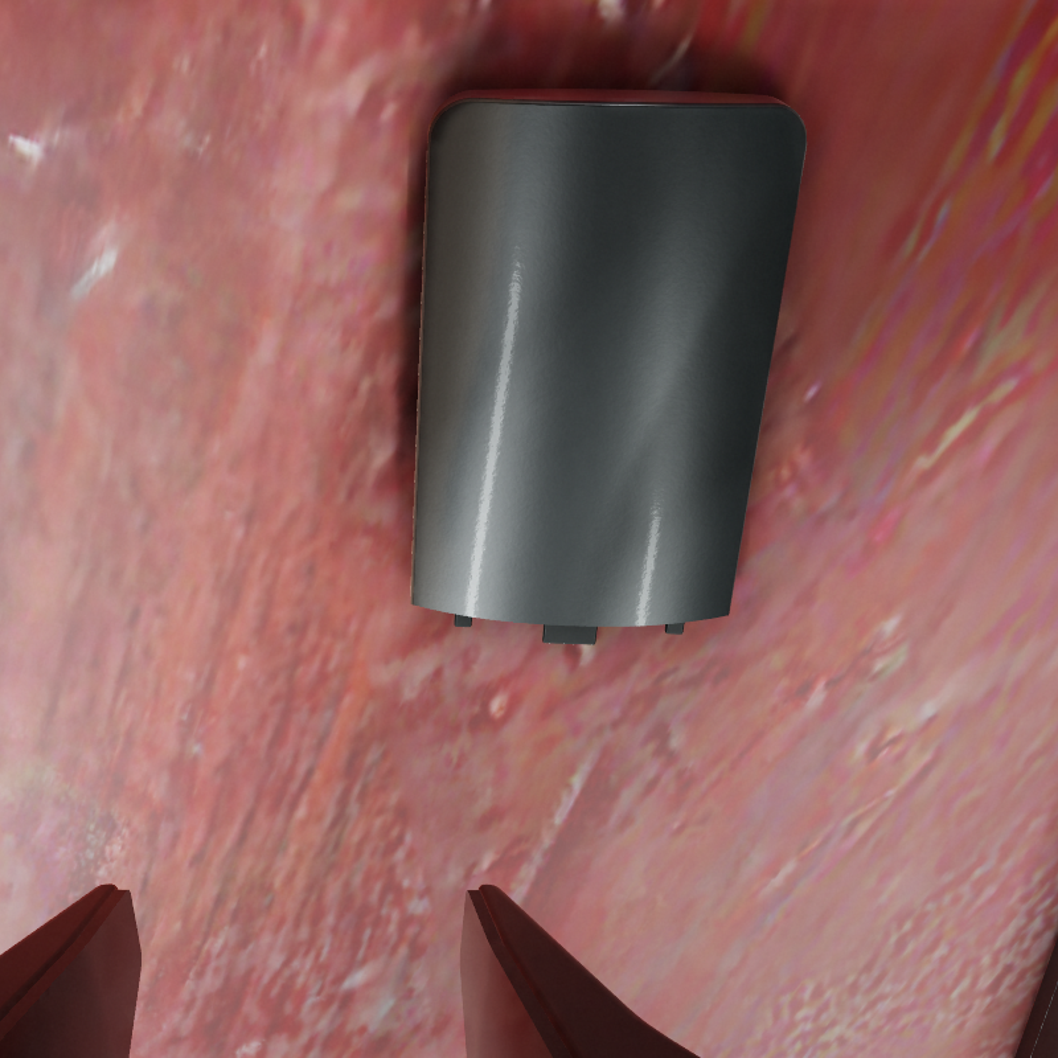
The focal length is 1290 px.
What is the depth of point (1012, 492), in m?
0.143
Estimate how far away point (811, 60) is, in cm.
12.3
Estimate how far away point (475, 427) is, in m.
0.135
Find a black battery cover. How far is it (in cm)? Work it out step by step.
Location: (554, 426)
Edge pixels: (598, 626), (618, 90)
Apparent size = sqrt((618 - 598)^2 + (626 - 90)^2) = 536 px
True size ≈ 5.7 cm
Distance = focal length * true size / apparent size = 1290 * 5.7 / 536 = 13.7 cm
